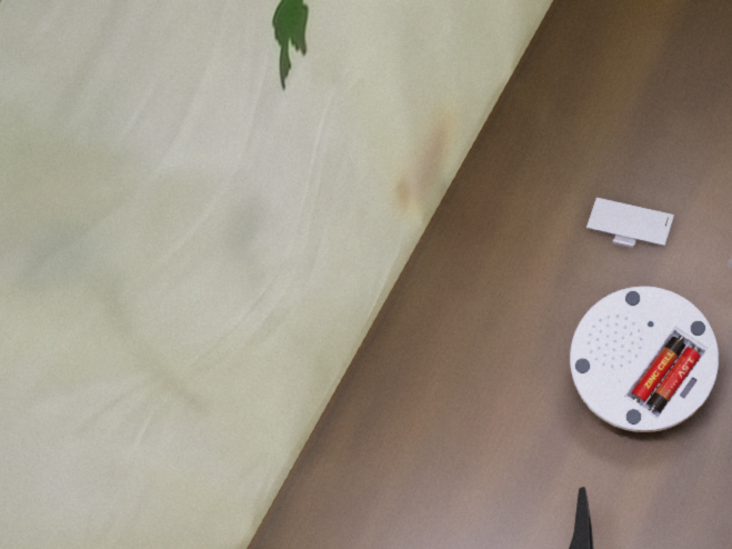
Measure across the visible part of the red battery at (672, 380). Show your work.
True span ≈ 4.4 cm
Opposite edges: (651, 409), (695, 350)
Span in the image = √((695 − 651)² + (409 − 350)²) = 74 px
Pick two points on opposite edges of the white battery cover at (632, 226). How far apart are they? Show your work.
True span ≈ 5.3 cm
Opposite edges: (589, 217), (667, 234)
Span in the image = √((667 − 589)² + (234 − 217)²) = 80 px
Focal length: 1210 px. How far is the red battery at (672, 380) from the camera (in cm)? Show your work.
Distance from the camera = focal length × true span / span in the image = 1210 × 4.4 / 74 = 71.9 cm
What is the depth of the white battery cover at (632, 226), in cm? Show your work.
Distance from the camera = focal length × true span / span in the image = 1210 × 5.3 / 80 = 80.2 cm
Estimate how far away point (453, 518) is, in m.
0.753
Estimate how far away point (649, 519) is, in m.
0.740
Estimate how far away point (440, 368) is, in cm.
78.6
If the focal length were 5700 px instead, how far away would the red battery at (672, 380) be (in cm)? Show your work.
Distance from the camera = focal length × true span / span in the image = 5700 × 4.4 / 74 = 338.9 cm
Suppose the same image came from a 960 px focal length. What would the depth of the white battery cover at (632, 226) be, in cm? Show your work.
Distance from the camera = focal length × true span / span in the image = 960 × 5.3 / 80 = 63.6 cm
